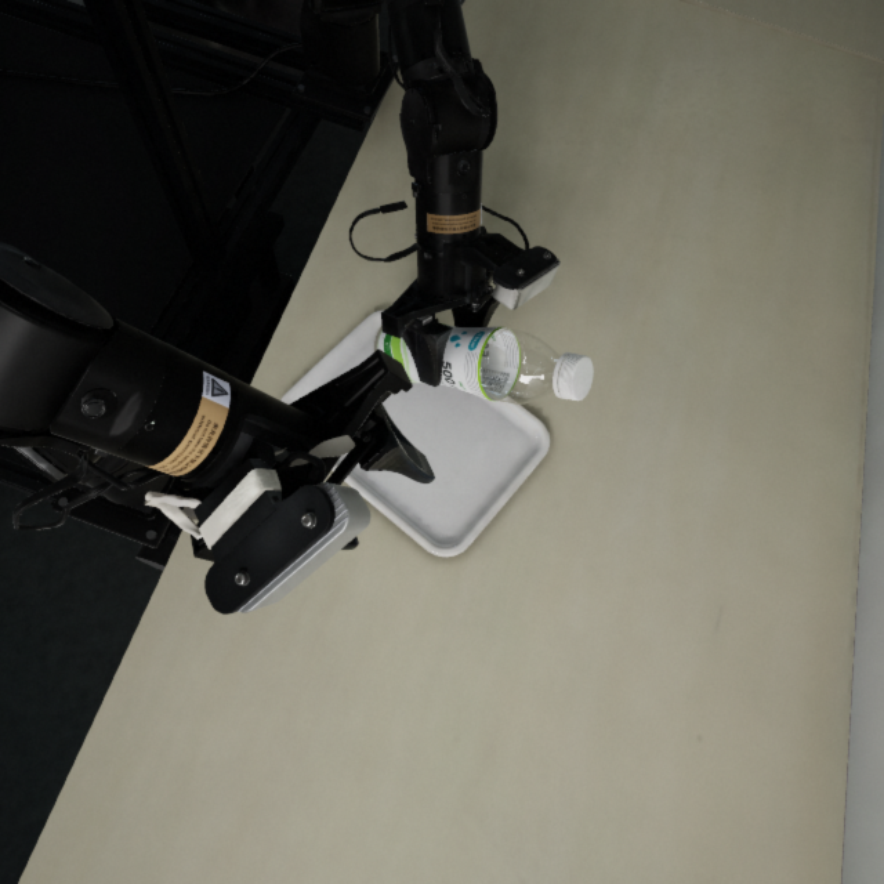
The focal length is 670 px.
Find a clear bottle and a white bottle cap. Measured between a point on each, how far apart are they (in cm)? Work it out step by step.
Clear bottle: pixel (477, 368), depth: about 60.5 cm
White bottle cap: pixel (575, 390), depth: about 57.2 cm
Gap in the image plane: about 8.5 cm
Depth gap = 60.5 - 57.2 = 3.3 cm
Distance = sqrt(gap in the image plane^2 + depth gap^2) = sqrt(8.5^2 + 3.3^2) = 9.1 cm
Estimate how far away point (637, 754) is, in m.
0.643
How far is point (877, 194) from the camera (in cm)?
94.0
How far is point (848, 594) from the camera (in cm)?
71.9
